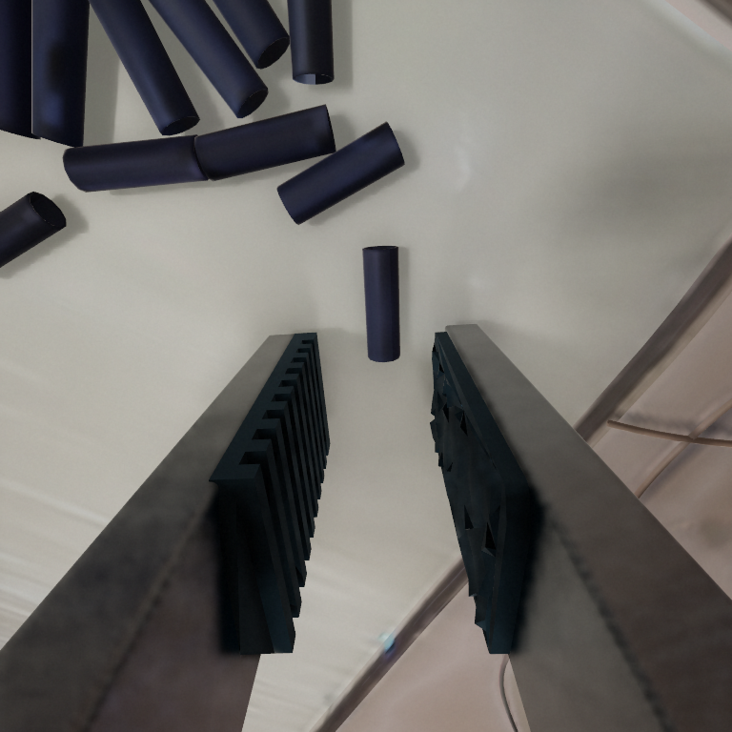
Pixel [513, 721] from the dark navy sleeve at [376, 274], distance? [millimetres] Leave out the unit.
137
which one closer to camera, the dark navy sleeve at [376, 274] or pixel [521, 548]?
pixel [521, 548]
What's the range from the camera to pixel [252, 447]? [millimetres] Leave out the unit.
38
